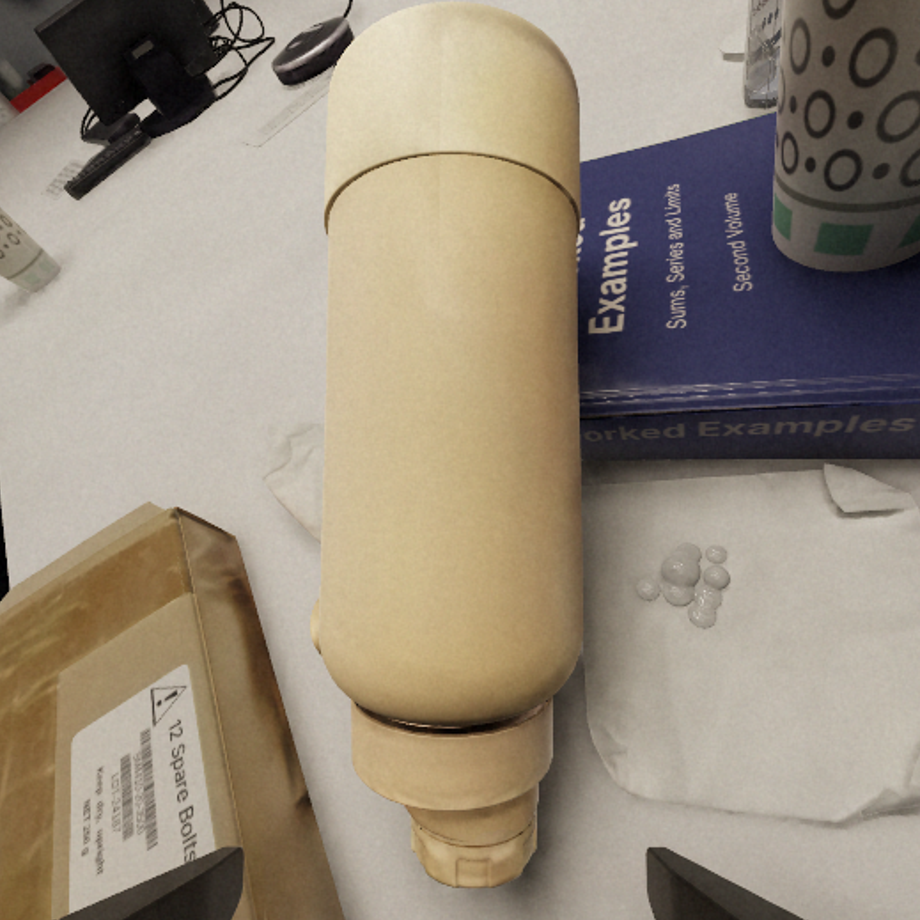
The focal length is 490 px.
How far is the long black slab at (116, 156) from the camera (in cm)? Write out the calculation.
True size ~ 17.2 cm
Endpoints: (69, 194), (145, 134)
Apparent size = sqrt((145 - 69)**2 + (194 - 134)**2) = 97 px
Depth = focal length * true size / apparent size = 490 * 17.2 / 97 = 86.9 cm
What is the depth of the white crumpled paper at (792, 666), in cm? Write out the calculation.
True size ~ 11.8 cm
Endpoints: (776, 473), (806, 818)
Apparent size = sqrt((806 - 776)**2 + (818 - 473)**2) = 346 px
Depth = focal length * true size / apparent size = 490 * 11.8 / 346 = 16.7 cm
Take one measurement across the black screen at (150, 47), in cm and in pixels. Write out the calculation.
True size ~ 26.0 cm
Endpoints: (81, 97), (198, 13)
Apparent size = sqrt((198 - 81)**2 + (97 - 13)**2) = 144 px
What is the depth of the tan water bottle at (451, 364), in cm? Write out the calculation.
True size ~ 20.6 cm
Endpoints: (451, 1), (451, 733)
Apparent size = 733 - 1 = 732 px
Depth = focal length * true size / apparent size = 490 * 20.6 / 732 = 13.8 cm
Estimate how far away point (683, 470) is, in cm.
22.0
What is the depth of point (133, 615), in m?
0.225
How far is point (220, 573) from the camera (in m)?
0.258
